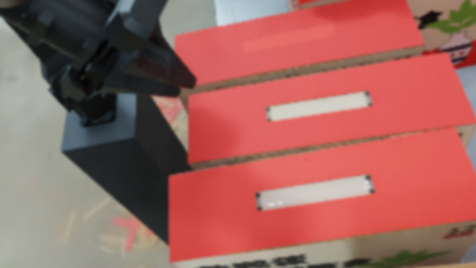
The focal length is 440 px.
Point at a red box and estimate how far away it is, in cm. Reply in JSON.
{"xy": [227, 140], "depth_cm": 45.8}
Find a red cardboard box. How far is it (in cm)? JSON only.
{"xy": [414, 205], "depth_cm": 37.7}
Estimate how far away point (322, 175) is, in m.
0.41
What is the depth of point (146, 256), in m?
1.44
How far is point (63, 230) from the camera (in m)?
1.57
